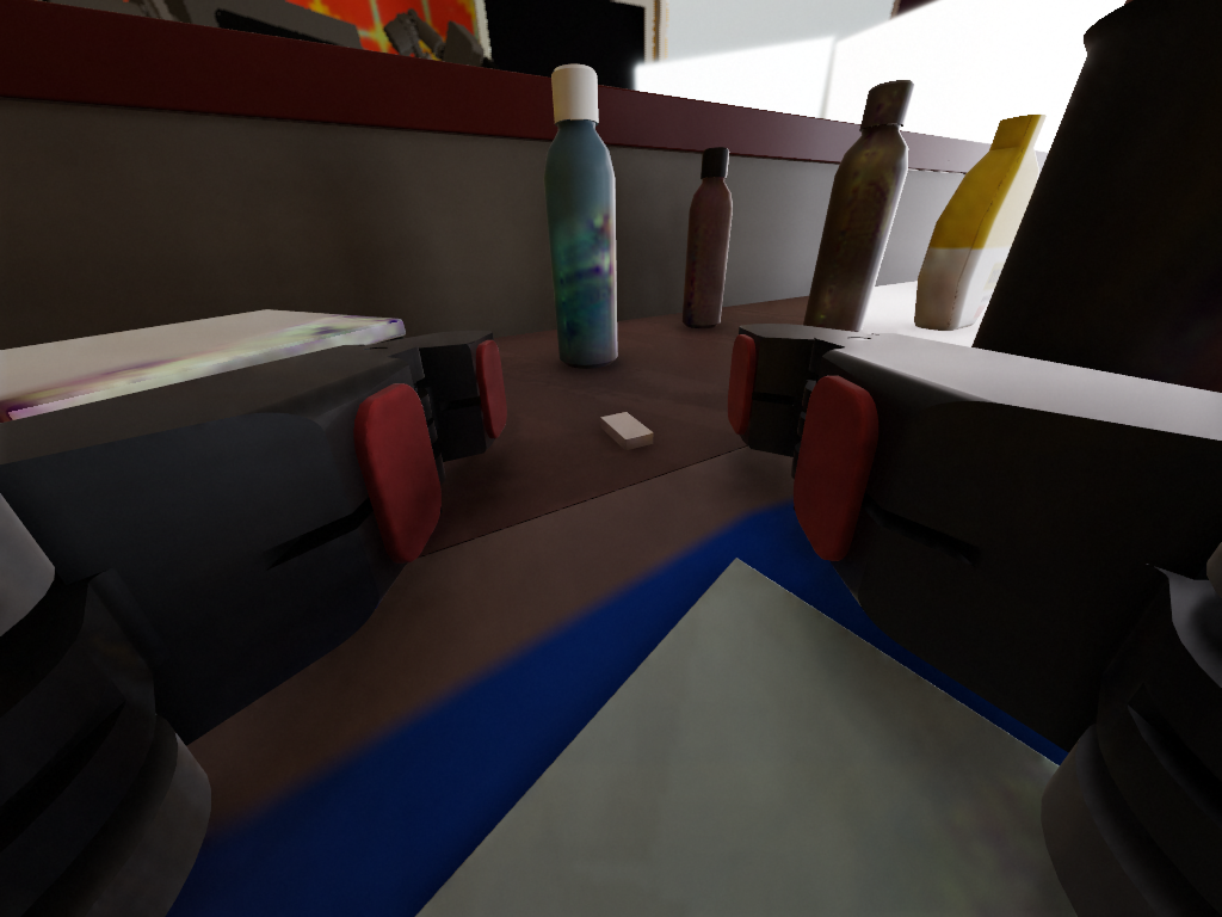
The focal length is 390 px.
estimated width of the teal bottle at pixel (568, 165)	4.5 cm
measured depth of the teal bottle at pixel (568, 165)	23.2 cm
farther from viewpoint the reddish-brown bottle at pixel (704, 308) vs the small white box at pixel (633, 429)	the reddish-brown bottle
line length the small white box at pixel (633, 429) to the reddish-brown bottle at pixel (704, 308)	26.0 cm
